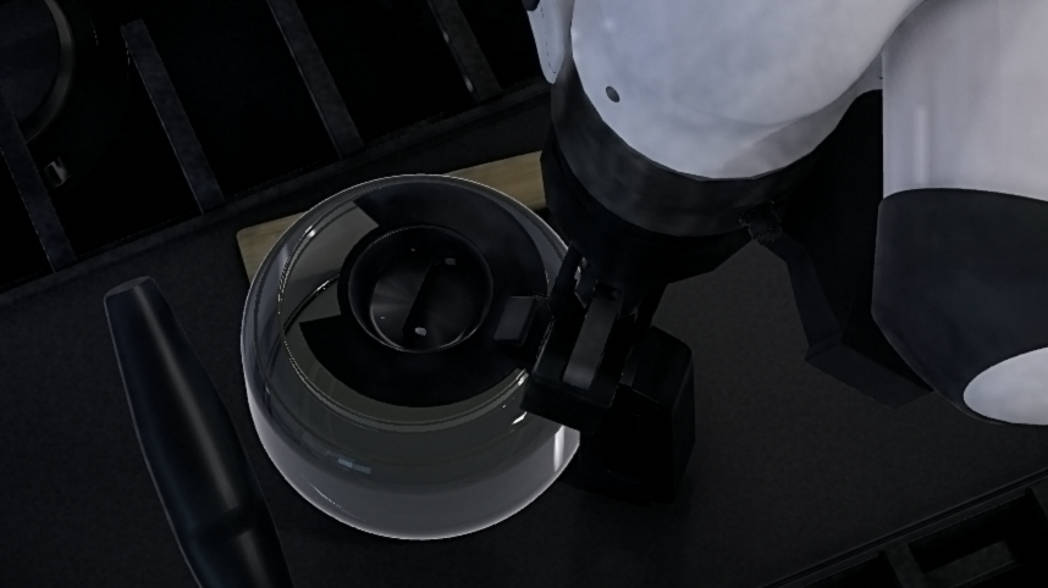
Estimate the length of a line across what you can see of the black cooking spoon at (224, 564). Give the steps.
True size ≈ 3.0 cm
Edges: (194, 576), (280, 543)
Size in pixels = √((280 − 194)² + (576 − 543)²) = 92 px
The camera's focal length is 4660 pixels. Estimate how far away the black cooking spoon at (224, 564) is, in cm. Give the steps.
Distance = focal length × true size / size in pixels = 4660 × 3.0 / 92 = 152.0 cm
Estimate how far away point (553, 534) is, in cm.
170.0
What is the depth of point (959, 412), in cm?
172.0
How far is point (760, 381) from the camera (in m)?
1.727
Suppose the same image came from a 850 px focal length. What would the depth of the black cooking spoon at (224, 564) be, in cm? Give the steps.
Distance = focal length × true size / size in pixels = 850 × 3.0 / 92 = 27.7 cm
